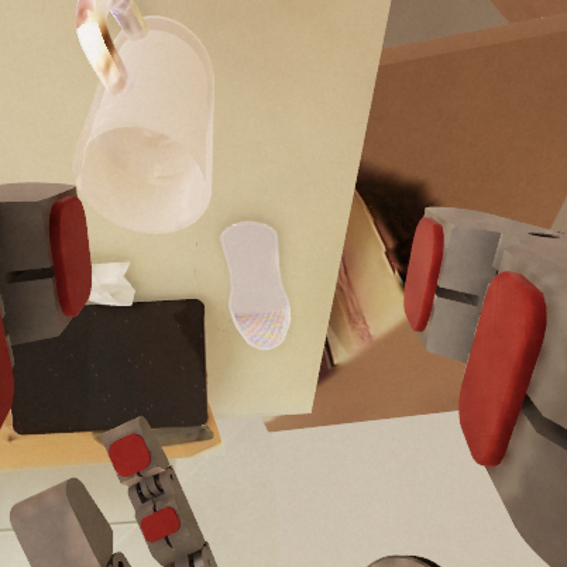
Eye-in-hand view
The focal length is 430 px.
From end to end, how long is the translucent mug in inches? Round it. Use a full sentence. The physical length of the translucent mug comes to roughly 6 inches.
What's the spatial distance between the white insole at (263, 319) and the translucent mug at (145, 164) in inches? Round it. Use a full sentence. The distance from the white insole at (263, 319) to the translucent mug at (145, 164) is 12 inches.
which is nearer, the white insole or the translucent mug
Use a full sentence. In the depth comparison of the white insole and the translucent mug, the closer one is the translucent mug.
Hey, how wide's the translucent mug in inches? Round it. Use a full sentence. A grasp on the translucent mug requires a jaw opening of about 3 inches.
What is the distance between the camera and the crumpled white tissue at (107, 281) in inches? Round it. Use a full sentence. The range from the camera to the crumpled white tissue at (107, 281) is 19 inches.
